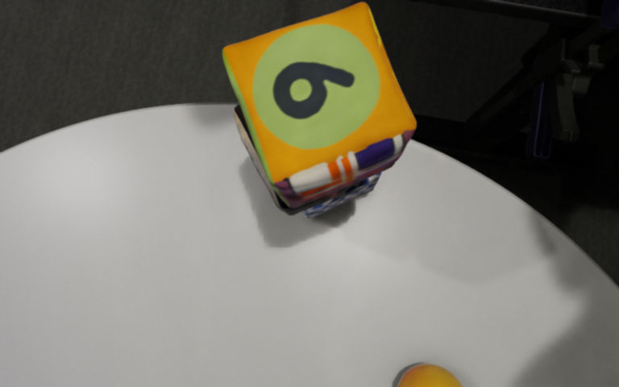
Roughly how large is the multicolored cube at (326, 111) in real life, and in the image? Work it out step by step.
True span ~ 8.8 cm
Opposite edges: (291, 25), (355, 182)
Span in pixels = sqrt((355 - 291)**2 + (182 - 25)**2) = 170 px
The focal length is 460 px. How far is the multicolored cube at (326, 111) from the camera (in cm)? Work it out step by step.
Distance from the camera = focal length * true span / span in pixels = 460 * 8.8 / 170 = 23.8 cm
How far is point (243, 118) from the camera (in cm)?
31.4
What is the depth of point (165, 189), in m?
0.46
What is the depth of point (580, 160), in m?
1.09
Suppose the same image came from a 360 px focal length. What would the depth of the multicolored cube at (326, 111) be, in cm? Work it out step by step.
Distance from the camera = focal length * true span / span in pixels = 360 * 8.8 / 170 = 18.6 cm
